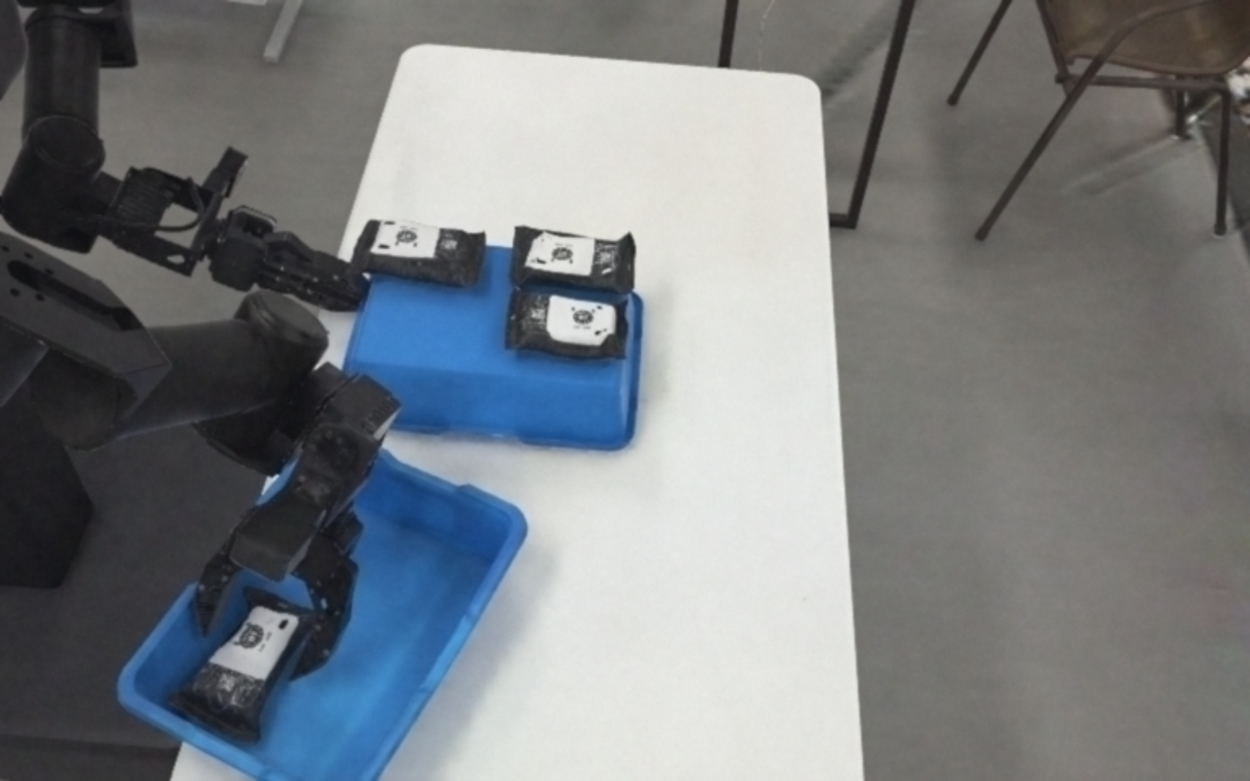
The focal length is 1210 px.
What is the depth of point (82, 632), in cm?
163.4
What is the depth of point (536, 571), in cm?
117.8
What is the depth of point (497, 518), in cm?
113.6
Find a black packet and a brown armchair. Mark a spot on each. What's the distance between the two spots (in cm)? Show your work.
Black packet: pixel (262, 641), depth ≈ 107.3 cm
Brown armchair: pixel (1136, 25), depth ≈ 220.3 cm
Difference in the image plane ≈ 154.1 cm
Depth difference = 220.3 - 107.3 = 113.0 cm
Straight-line distance = √(difference in the image plane² + depth difference²) = √(154.1² + 113.0²) = 191.1 cm
